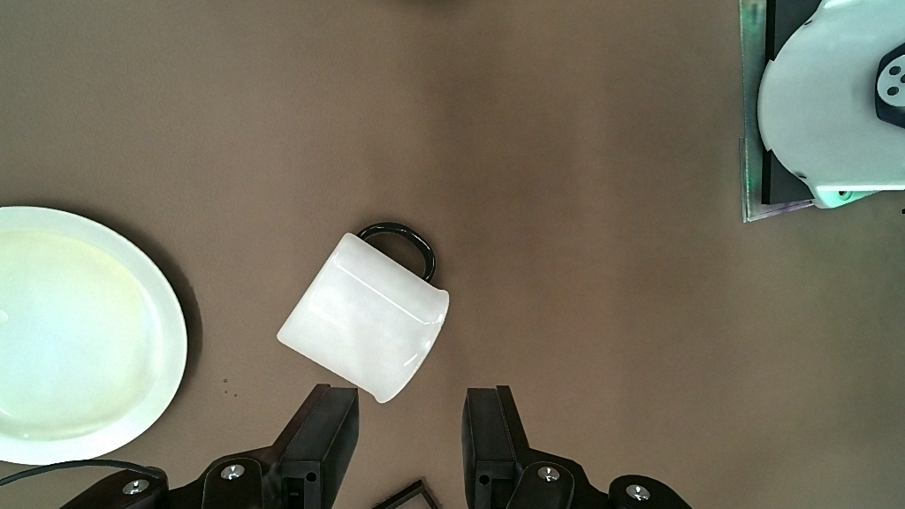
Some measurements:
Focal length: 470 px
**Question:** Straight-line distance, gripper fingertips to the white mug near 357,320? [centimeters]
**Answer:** The gap is 12.7 cm.

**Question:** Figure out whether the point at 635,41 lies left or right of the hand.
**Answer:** I'd say right.

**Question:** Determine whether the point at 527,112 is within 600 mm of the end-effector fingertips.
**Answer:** yep

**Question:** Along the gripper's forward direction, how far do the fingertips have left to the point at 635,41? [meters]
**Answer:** Roughly 0.233 m.

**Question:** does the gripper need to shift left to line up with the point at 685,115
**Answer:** nope

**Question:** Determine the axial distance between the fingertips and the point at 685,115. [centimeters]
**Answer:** Approx. 24.4 cm.

